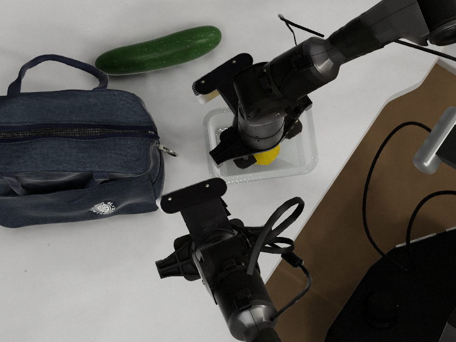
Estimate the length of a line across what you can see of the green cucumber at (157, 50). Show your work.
Real size ≈ 4.2 cm
Edges: (154, 38), (163, 68)
Size in the image = √((163 - 154)² + (68 - 38)²) = 31 px
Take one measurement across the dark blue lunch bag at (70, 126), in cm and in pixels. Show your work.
Real size ≈ 21.5 cm
Edges: (62, 56), (81, 221)
Size in the image = √((81 - 62)² + (221 - 56)²) = 166 px
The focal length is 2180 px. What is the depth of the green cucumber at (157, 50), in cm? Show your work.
Distance from the camera = focal length · real size / size in the image = 2180 · 4.2 / 31 = 295.4 cm
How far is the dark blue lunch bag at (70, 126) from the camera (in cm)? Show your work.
Distance from the camera = focal length · real size / size in the image = 2180 · 21.5 / 166 = 282.3 cm
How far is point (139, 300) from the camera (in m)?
2.813
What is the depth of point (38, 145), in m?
2.673
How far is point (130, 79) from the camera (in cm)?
289.2
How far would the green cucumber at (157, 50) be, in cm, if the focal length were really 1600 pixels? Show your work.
Distance from the camera = focal length · real size / size in the image = 1600 · 4.2 / 31 = 216.8 cm
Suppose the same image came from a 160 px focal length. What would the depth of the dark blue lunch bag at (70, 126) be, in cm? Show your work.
Distance from the camera = focal length · real size / size in the image = 160 · 21.5 / 166 = 20.7 cm
